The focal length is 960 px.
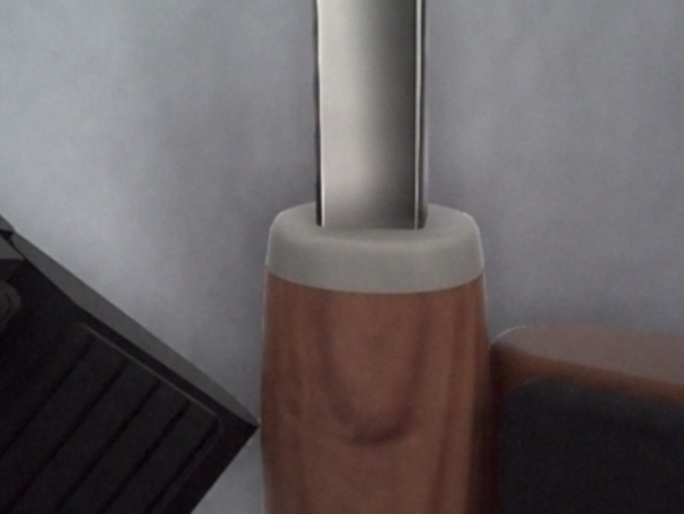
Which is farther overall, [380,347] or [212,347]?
[212,347]

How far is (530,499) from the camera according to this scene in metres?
0.079

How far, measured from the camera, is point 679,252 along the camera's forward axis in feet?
0.383

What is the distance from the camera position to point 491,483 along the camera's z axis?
8.8 centimetres

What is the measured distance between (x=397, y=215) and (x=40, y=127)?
53mm

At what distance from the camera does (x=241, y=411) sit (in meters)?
0.094

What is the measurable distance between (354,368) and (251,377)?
4.1 cm

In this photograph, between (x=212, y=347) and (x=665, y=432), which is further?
(x=212, y=347)

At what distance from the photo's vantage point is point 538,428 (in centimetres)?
7.7

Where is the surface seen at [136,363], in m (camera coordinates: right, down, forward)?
(-0.017, 0.009, 0.081)

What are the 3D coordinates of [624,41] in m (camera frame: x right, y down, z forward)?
(0.033, -0.025, 0.112)

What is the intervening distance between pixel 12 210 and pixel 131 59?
23 millimetres

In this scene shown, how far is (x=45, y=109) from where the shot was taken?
0.113 metres

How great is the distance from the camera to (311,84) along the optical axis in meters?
0.112

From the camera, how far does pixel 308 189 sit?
0.115 m

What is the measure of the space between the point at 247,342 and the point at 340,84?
49 millimetres
